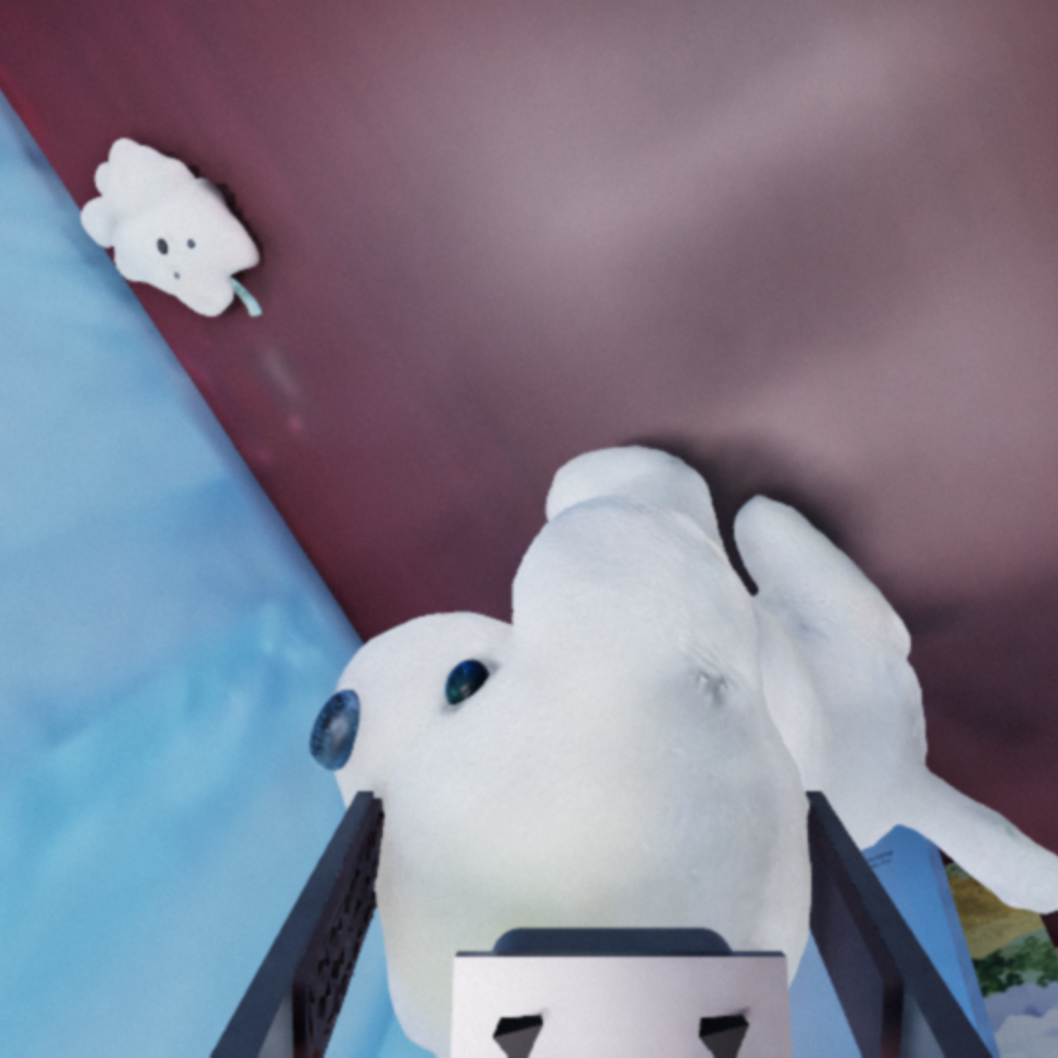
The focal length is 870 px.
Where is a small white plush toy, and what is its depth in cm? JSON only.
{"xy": [184, 221], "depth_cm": 35.4}
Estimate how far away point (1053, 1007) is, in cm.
31.0
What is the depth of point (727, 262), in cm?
34.2
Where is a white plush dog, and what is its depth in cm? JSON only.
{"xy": [685, 788], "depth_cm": 15.1}
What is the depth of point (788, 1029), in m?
0.069
